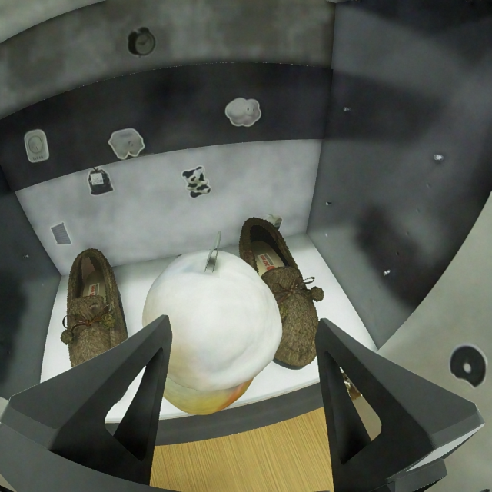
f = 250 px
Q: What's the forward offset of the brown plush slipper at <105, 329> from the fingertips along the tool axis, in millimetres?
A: 114 mm.
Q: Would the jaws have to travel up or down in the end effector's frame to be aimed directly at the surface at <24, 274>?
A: Down.
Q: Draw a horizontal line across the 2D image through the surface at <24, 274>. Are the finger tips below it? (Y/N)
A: Y.
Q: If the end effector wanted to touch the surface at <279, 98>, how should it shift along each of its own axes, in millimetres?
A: Right by 47 mm; up by 131 mm; forward by 281 mm.
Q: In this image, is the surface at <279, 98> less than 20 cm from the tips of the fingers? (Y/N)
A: N.
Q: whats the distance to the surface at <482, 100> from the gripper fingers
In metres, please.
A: 0.241 m.
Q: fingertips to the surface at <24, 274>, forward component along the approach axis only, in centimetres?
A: 15.2 cm.
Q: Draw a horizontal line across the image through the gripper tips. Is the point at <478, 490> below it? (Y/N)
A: Y.
